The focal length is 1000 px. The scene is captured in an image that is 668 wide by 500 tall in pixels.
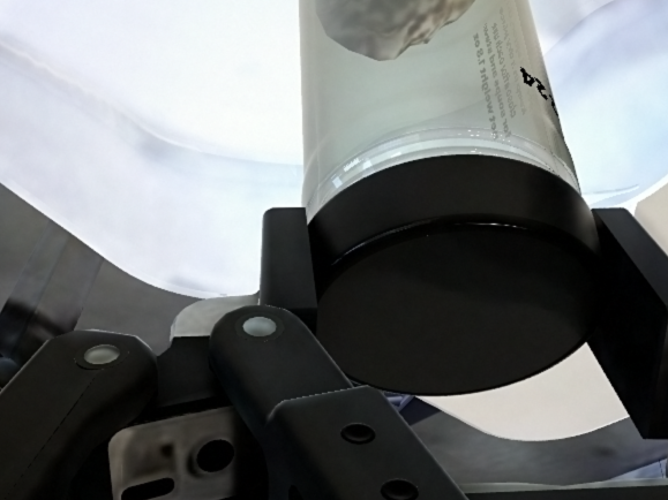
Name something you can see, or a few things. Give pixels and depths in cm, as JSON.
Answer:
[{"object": "small black disc", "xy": [492, 283], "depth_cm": 15.2}]

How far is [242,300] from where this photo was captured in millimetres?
138

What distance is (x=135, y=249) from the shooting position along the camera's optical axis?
33.4 centimetres

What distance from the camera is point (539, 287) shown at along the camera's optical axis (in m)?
0.15

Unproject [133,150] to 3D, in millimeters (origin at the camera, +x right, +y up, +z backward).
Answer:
(-68, 34, -342)

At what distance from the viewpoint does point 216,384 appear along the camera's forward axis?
0.12 m

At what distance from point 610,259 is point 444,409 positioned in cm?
37.3

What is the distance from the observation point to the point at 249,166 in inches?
14.11

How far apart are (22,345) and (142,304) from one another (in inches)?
43.70

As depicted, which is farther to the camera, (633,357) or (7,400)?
(633,357)

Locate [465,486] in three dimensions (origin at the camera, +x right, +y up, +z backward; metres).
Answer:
(0.013, -0.024, -0.101)

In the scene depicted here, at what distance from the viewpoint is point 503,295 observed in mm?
155

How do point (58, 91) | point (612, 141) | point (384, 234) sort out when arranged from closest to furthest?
point (384, 234)
point (612, 141)
point (58, 91)

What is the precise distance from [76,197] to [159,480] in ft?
0.71

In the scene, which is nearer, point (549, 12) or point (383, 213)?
point (383, 213)

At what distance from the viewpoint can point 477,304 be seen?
0.514 feet

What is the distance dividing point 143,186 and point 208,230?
27mm

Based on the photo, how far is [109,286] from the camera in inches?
75.25
